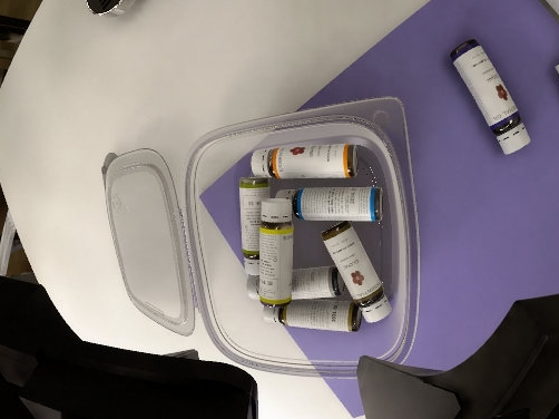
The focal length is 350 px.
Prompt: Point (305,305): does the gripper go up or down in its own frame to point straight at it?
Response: Move the gripper down.

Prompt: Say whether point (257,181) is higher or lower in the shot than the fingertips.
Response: Point (257,181) is higher in the shot.

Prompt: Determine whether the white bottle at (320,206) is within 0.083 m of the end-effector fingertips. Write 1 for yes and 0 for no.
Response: 0

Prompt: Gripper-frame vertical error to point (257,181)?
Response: You'd move 3.7 cm up.

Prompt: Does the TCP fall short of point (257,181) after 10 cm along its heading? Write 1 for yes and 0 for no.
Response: 1

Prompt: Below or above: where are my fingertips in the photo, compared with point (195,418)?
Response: In the photo, the fingertips are above point (195,418).

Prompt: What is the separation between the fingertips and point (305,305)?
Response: Estimated at 11.7 cm.

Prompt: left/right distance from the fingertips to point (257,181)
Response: My estimate is 2.1 cm to the left.

